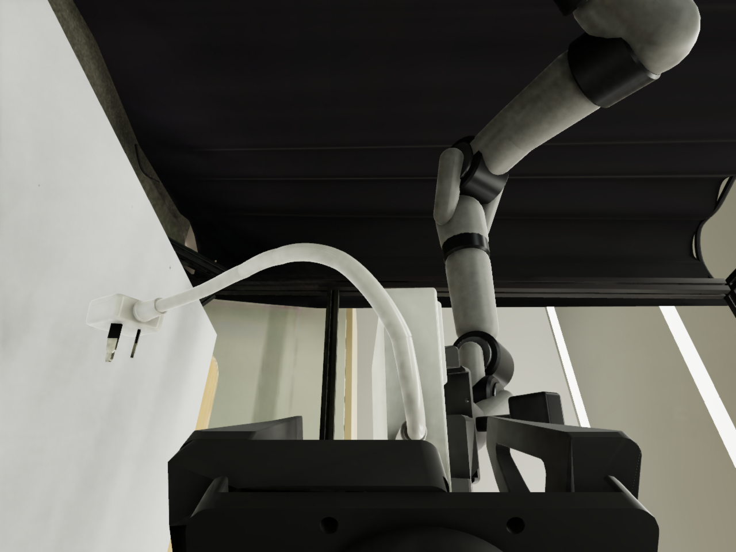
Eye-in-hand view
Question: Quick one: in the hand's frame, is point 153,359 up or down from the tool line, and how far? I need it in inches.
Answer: 2.1 in down

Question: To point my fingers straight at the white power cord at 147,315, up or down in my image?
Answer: Up

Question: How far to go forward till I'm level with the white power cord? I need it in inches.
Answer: 3.1 in

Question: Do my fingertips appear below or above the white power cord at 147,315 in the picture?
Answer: Below

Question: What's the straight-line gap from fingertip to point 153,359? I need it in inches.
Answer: 14.0 in

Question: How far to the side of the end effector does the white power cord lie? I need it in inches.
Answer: 5.6 in to the left

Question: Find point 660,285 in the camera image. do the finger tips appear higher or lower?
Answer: Lower

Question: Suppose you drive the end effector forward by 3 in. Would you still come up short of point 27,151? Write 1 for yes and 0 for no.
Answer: 1

